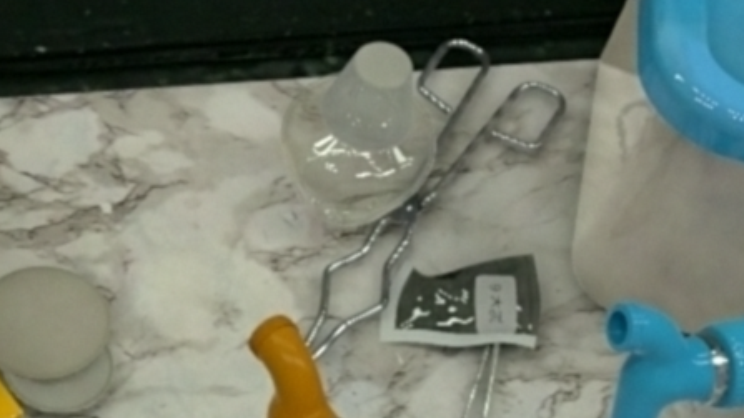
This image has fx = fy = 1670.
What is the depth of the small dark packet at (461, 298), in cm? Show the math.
Physical span ≈ 7.4 cm
Edge pixels: (389, 297), (540, 300)
Apparent span = √((540 − 389)² + (300 − 297)²) = 151 px
Depth = focal length × physical span / apparent span = 1670 × 7.4 / 151 = 81.8 cm
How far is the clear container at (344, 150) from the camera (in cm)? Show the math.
Physical span ≈ 7.4 cm
Edge pixels: (281, 130), (425, 176)
Apparent span = √((425 − 281)² + (176 − 130)²) = 151 px
Depth = focal length × physical span / apparent span = 1670 × 7.4 / 151 = 81.8 cm
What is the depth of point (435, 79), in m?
0.905
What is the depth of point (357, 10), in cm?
92.0
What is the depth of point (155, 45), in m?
0.900
